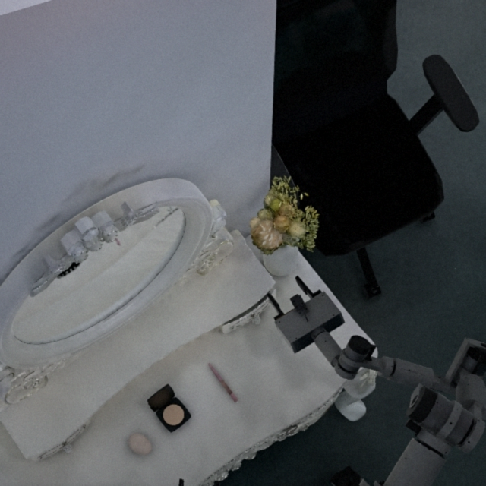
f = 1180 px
A grasp on the black makeup compact requires a jaw opening of about seven centimetres.
The estimated depth of the oval mirror from the camera is two hundred sixty-four centimetres.
For the beige makeup sponge, the width is six centimetres.
The beige makeup sponge located at x=143, y=442 and the small white drawer located at x=247, y=314 are forty centimetres apart.
